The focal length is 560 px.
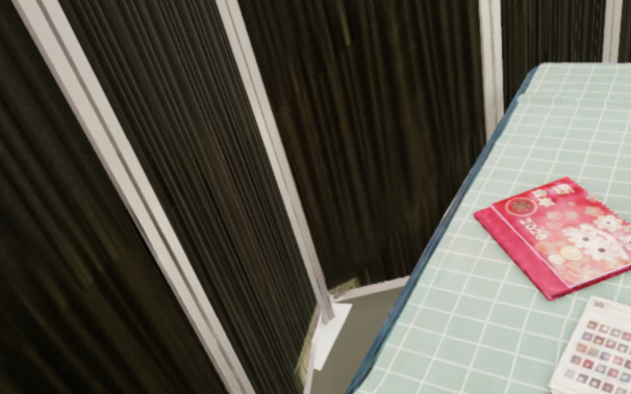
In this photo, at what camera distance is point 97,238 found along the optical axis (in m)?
0.79

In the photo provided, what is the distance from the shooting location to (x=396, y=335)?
0.76 m

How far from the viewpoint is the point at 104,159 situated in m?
0.77

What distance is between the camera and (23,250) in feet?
2.30

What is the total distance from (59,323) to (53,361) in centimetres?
5.1

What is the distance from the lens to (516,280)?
0.79 m

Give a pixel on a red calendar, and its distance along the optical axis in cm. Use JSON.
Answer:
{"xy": [549, 236], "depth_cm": 82.4}

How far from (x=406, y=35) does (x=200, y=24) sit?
0.48m

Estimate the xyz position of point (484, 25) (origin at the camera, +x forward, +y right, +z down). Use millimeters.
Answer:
(1304, 395, -401)

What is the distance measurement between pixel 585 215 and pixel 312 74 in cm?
74.3

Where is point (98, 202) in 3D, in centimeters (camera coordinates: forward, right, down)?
(78.1, -29.7, 0.7)

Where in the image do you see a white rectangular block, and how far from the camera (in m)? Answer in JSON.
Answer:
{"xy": [606, 378], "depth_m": 0.623}

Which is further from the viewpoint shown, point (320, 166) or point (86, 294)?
point (320, 166)

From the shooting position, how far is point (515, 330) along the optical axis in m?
0.72

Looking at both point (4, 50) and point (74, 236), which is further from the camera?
point (74, 236)

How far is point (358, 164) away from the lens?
1516 millimetres

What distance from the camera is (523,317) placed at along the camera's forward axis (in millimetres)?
734

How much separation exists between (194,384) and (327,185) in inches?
27.86

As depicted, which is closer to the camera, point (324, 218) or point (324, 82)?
point (324, 82)
